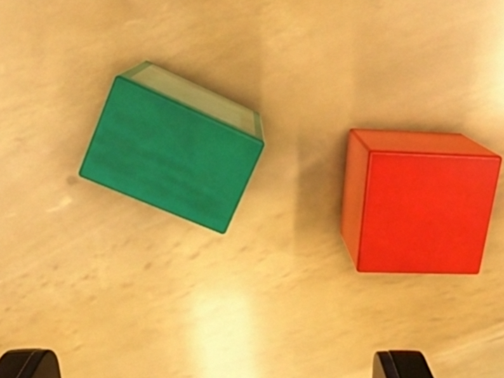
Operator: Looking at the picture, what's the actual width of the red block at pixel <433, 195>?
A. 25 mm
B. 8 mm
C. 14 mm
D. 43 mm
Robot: D
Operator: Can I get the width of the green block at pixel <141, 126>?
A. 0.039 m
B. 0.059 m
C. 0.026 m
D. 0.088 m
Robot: A
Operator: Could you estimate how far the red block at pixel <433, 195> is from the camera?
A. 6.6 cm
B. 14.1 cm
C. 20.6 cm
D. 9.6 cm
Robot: B
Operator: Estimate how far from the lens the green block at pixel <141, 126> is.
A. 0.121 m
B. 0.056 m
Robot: A
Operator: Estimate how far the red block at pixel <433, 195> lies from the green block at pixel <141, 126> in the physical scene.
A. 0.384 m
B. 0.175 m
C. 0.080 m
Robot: C
